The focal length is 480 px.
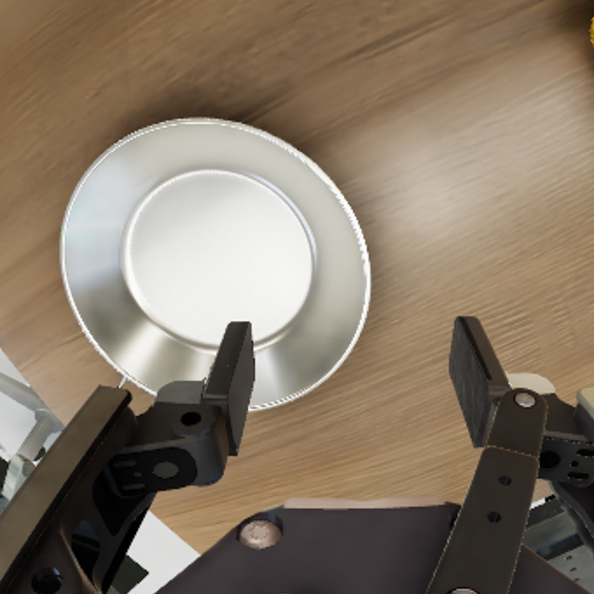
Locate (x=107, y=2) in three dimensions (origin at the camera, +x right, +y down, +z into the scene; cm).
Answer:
(-8.3, -12.3, 16.8)

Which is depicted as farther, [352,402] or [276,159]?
[352,402]

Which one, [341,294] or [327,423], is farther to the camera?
[327,423]

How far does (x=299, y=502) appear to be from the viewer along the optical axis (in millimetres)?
85

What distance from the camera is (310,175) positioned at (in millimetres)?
177

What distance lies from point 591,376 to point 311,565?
0.770 feet

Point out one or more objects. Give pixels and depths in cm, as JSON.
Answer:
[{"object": "silver pan", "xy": [198, 221], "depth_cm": 20.9}]

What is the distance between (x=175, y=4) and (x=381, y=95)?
9.4cm

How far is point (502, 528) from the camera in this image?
2.66 inches

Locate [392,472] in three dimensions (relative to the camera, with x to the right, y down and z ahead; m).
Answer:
(0.056, 0.108, 0.277)

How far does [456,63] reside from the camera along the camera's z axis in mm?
172

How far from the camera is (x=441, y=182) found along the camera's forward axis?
19.6 centimetres

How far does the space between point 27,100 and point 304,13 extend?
133 millimetres

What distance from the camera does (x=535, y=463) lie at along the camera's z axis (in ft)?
0.26

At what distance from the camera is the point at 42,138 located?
19.7 cm

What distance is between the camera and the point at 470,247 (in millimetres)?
208

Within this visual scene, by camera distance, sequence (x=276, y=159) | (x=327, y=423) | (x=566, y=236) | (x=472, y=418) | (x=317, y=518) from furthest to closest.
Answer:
(x=327, y=423) > (x=566, y=236) > (x=276, y=159) > (x=472, y=418) > (x=317, y=518)
